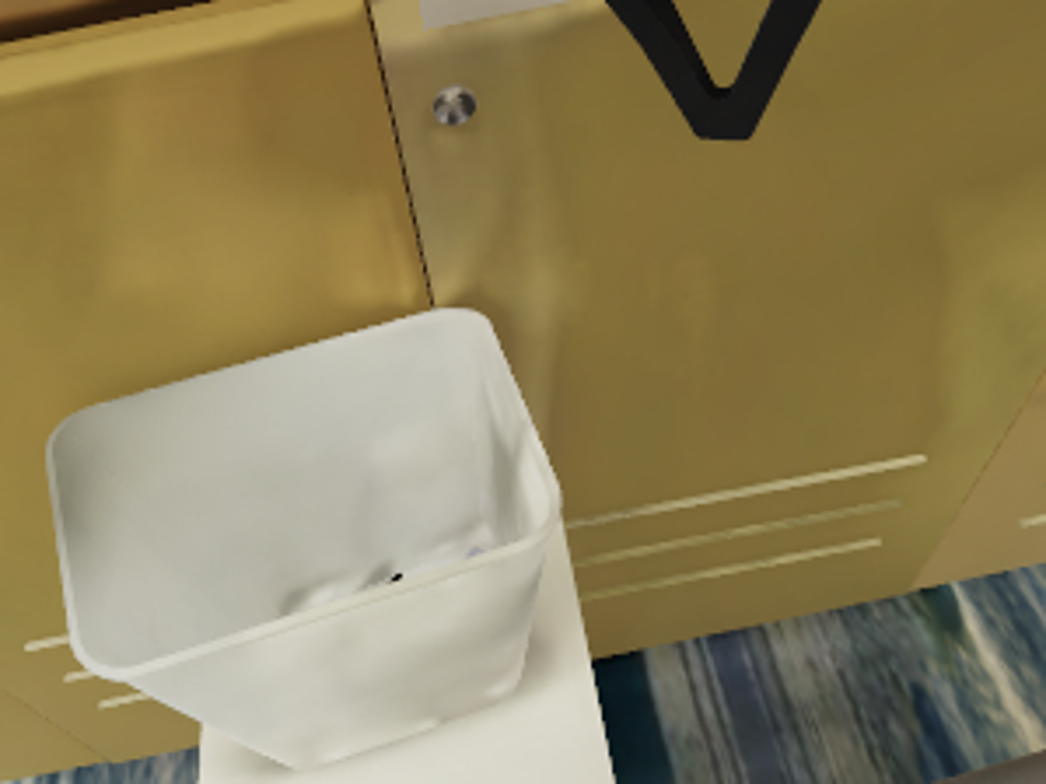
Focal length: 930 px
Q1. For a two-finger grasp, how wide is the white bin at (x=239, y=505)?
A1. 23.1 cm or so.

